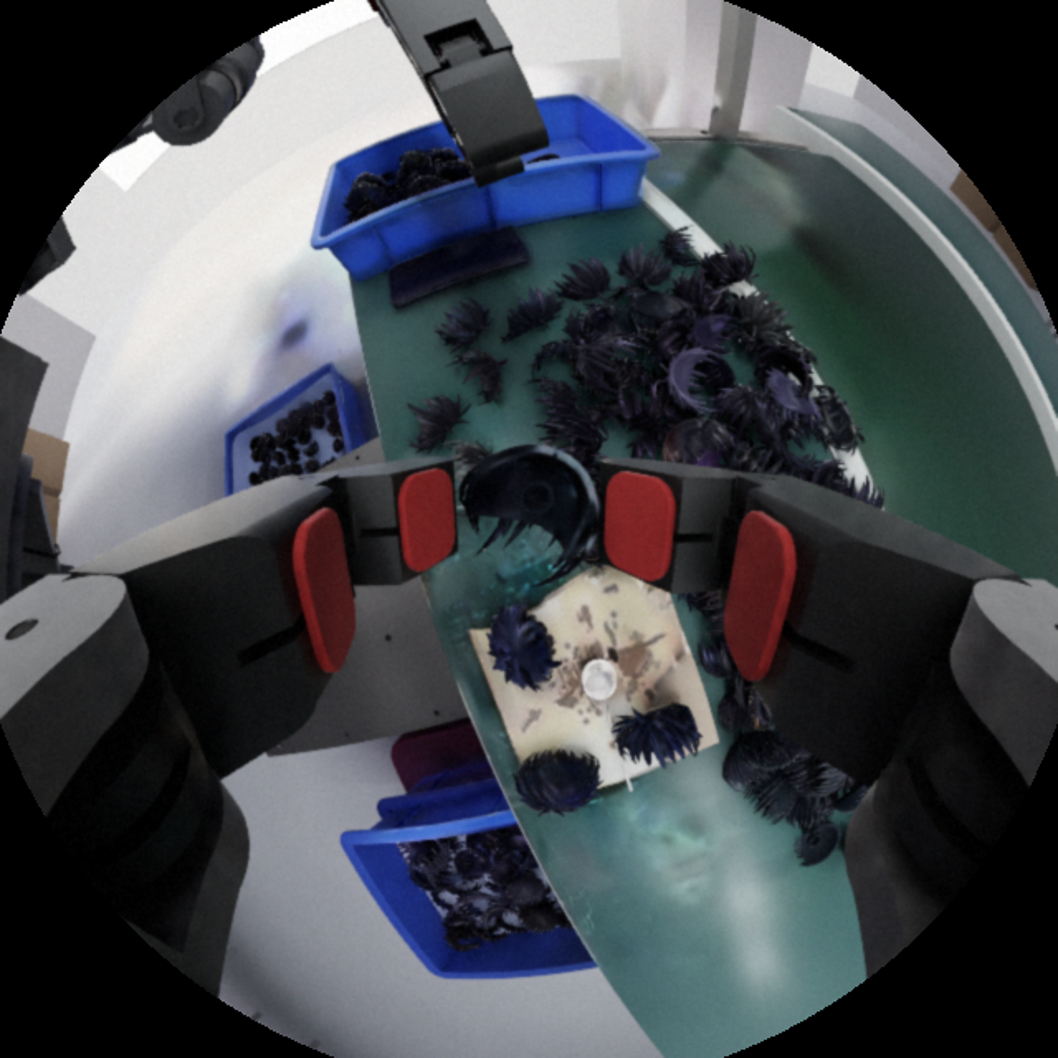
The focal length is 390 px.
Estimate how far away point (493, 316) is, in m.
0.35
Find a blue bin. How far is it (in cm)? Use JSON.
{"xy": [354, 427], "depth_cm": 108.5}
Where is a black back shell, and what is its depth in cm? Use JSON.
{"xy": [526, 485], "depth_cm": 15.5}
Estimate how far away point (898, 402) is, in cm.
30.4
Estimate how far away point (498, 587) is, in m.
0.31
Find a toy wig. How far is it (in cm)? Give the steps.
Pixel: (526, 642)
Opposite edges: (492, 616), (548, 681)
Size in the image = √((548 − 492)² + (681 − 616)²) = 86 px
Physical size ≈ 6.1 cm
Distance from the camera = focal length × physical size ÷ size in the image = 390 × 6.1 ÷ 86 = 27.7 cm
